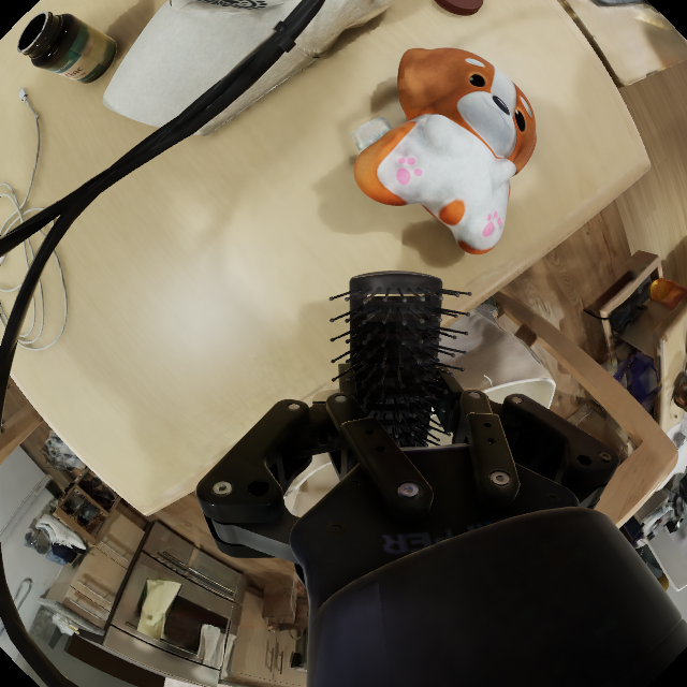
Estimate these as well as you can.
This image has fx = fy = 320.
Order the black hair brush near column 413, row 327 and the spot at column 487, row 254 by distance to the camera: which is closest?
black hair brush near column 413, row 327

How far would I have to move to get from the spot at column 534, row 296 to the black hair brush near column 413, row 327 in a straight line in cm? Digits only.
111.0

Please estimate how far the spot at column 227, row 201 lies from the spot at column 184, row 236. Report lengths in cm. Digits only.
4.3

